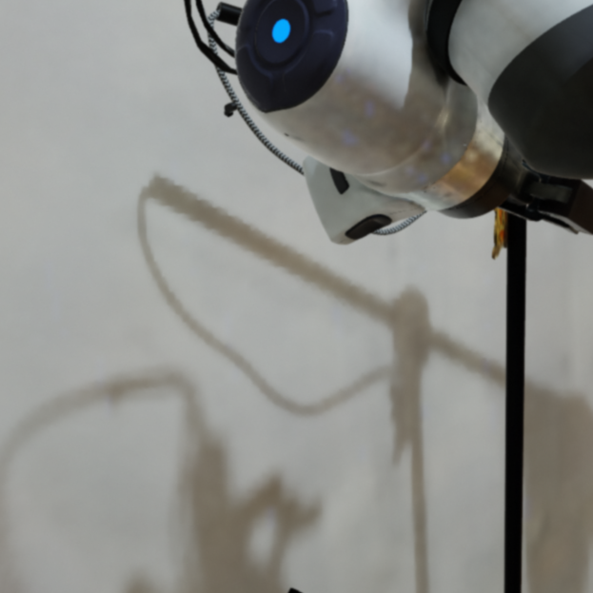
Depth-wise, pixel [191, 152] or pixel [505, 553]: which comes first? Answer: It's pixel [191, 152].
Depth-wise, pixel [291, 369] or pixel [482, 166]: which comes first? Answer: It's pixel [482, 166].
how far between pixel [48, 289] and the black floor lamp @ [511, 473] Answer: That's roughly 20.6 inches.
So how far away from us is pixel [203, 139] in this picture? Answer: Depth: 31.0 inches.
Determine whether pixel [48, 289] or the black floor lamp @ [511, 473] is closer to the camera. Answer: Pixel [48, 289] is closer.
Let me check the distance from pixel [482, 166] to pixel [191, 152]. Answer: Estimated: 15.4 inches.
